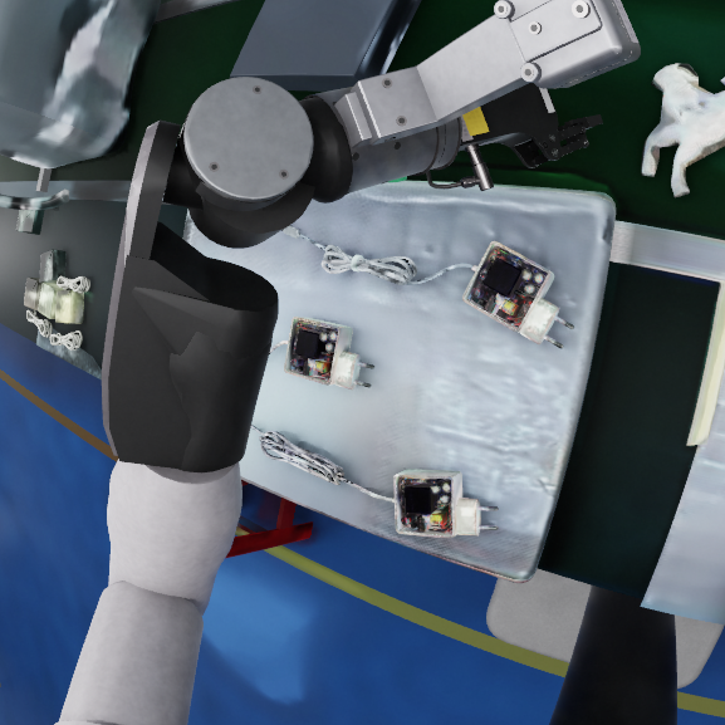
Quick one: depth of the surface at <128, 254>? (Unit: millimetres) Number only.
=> 225
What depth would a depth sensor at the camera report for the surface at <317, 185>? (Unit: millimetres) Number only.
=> 253
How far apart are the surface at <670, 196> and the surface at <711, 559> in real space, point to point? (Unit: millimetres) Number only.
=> 339
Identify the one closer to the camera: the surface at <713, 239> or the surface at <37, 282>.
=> surface at <713, 239>
